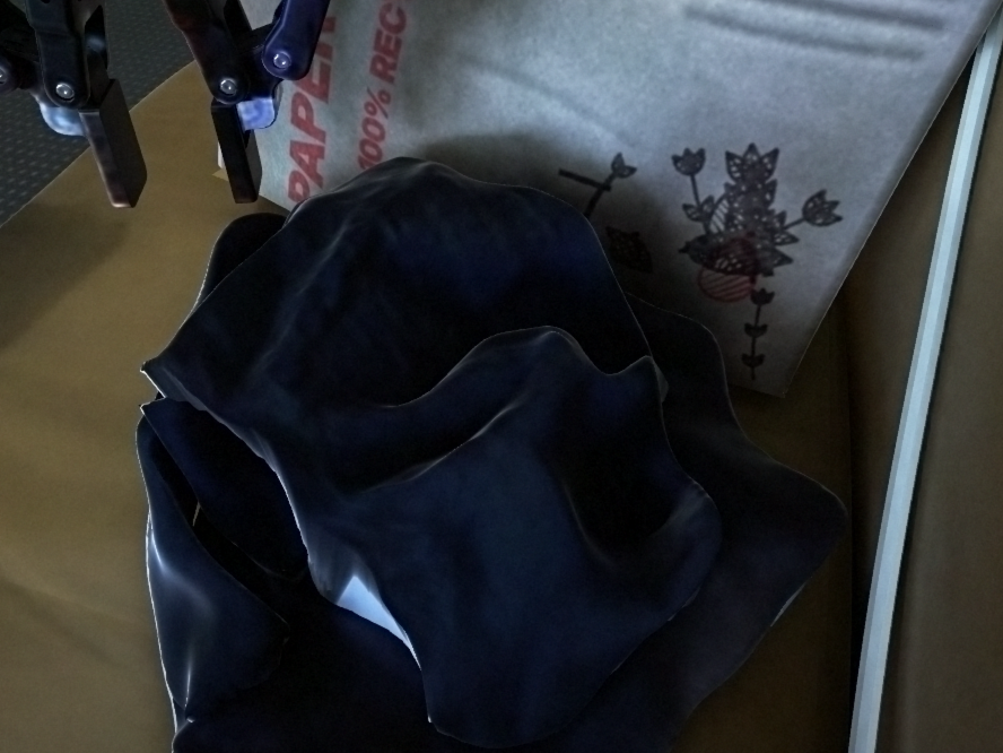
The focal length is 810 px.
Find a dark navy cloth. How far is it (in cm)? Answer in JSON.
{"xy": [529, 427], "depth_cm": 21.5}
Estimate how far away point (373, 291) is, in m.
0.256
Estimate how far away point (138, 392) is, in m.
0.349
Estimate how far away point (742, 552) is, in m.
0.237
